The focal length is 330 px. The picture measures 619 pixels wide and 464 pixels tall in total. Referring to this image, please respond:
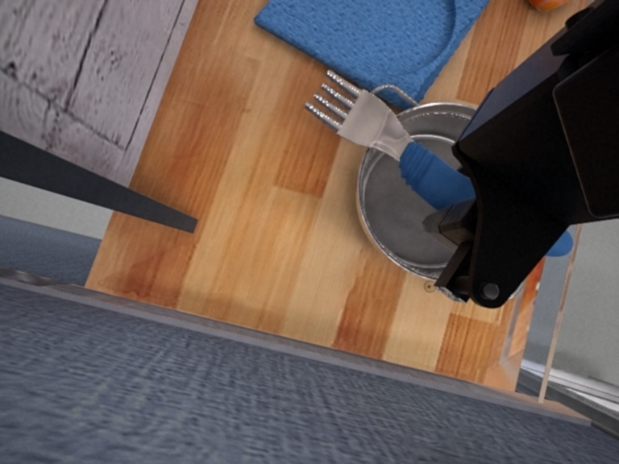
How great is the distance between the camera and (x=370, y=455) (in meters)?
0.10

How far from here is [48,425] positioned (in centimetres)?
7.4

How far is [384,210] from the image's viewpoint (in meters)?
0.21

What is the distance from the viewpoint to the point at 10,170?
2.95 inches

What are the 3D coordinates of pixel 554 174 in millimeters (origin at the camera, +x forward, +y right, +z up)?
(92, 67, 16)

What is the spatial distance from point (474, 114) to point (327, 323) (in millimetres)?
139

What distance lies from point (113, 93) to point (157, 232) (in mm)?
79

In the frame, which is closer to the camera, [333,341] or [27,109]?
[27,109]

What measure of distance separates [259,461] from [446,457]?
6.2cm

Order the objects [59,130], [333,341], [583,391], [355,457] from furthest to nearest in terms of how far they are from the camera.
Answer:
[583,391], [333,341], [59,130], [355,457]

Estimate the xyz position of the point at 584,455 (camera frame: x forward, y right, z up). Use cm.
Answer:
(13.6, 11.2, -9.1)

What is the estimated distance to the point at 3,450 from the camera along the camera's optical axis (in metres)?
0.06

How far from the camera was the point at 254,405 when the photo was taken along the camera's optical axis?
0.11 m

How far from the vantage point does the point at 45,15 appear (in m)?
0.12

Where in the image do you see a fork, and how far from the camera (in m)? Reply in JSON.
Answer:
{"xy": [373, 130], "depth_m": 0.167}

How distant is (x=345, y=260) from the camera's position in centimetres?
20.8

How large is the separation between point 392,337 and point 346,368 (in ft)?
0.14

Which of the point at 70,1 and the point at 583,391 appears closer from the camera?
the point at 70,1
